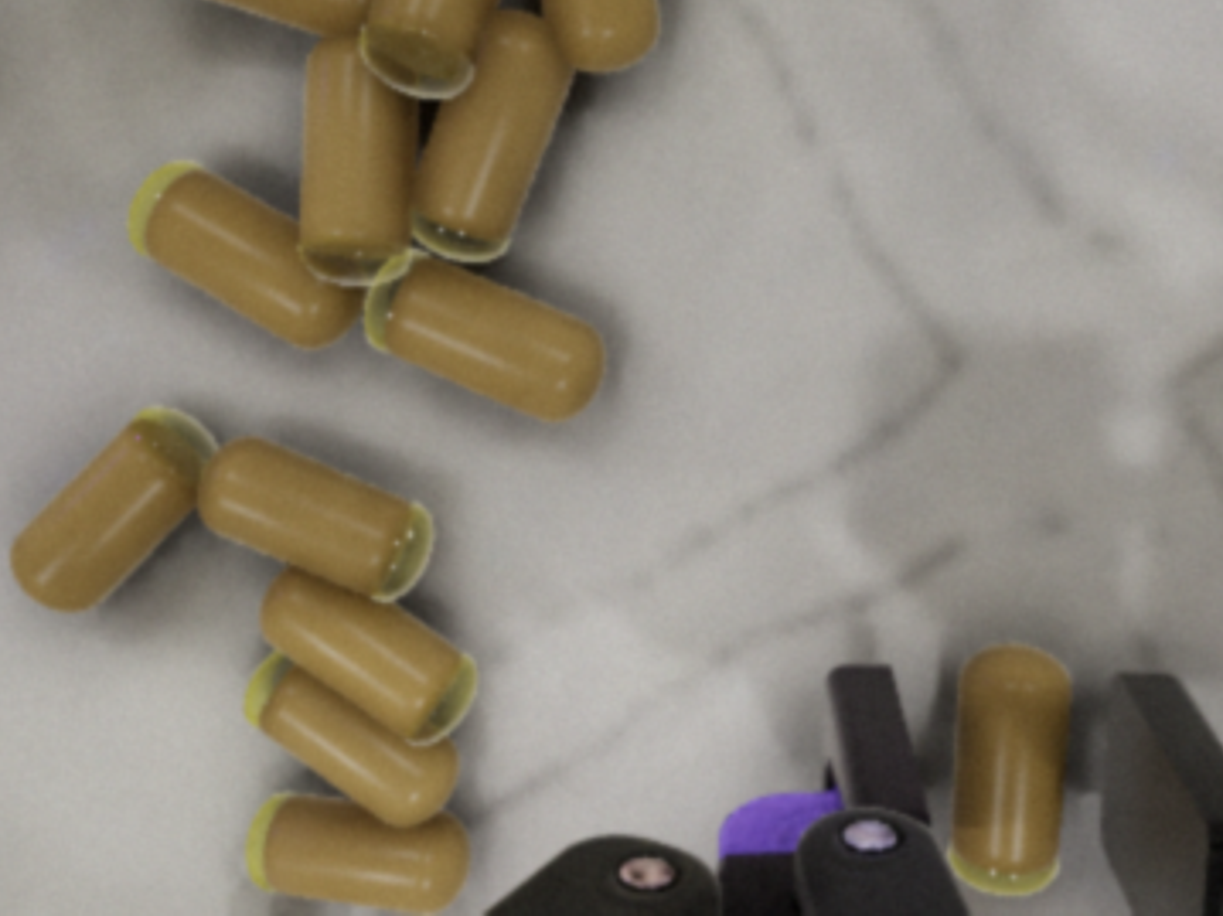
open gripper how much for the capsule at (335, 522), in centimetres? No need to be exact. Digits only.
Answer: 1
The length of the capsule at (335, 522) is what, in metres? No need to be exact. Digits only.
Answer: 0.03
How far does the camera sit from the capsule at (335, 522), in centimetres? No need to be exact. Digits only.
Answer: 17
